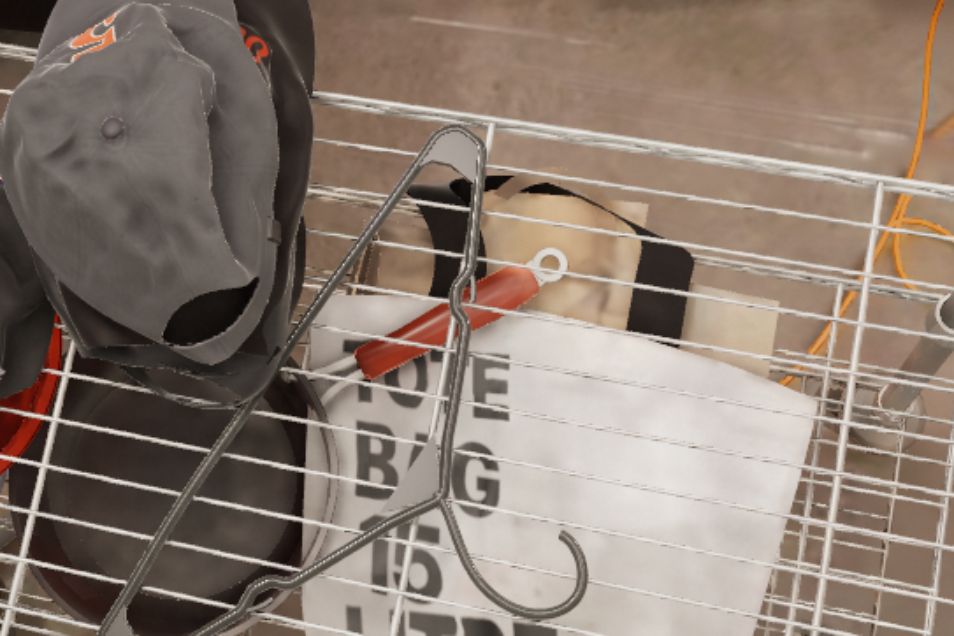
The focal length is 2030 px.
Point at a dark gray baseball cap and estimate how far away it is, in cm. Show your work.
Pixel: (144, 81)
Endpoints: (88, 303), (234, 5)
Size in pixels = sqrt((234 - 88)^2 + (303 - 5)^2) = 332 px
Real size: about 20.8 cm
Distance = focal length * real size / size in pixels = 2030 * 20.8 / 332 = 127.2 cm
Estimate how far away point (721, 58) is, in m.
2.290
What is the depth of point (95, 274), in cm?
120.7
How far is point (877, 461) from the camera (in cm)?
214.5
